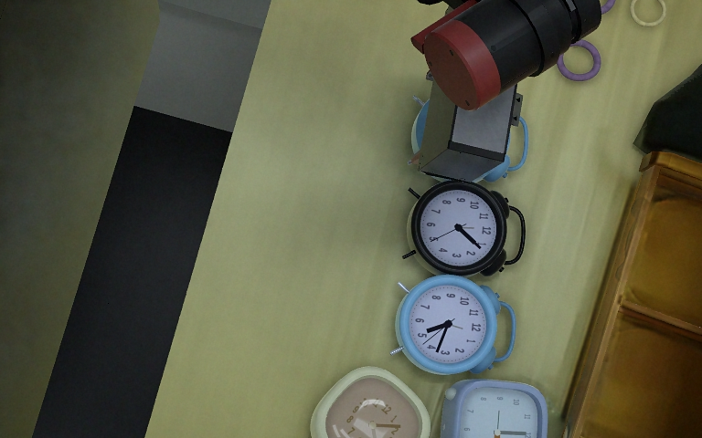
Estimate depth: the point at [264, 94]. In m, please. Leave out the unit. 1.02
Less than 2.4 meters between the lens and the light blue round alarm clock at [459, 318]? Yes
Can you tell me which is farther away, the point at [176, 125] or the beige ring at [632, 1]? point at [176, 125]
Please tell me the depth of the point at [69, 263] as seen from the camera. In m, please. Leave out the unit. 0.59
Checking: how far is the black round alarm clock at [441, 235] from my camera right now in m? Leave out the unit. 0.98
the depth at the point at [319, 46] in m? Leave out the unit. 1.03
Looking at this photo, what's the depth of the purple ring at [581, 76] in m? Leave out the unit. 1.04
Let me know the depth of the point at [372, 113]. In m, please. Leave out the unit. 1.02
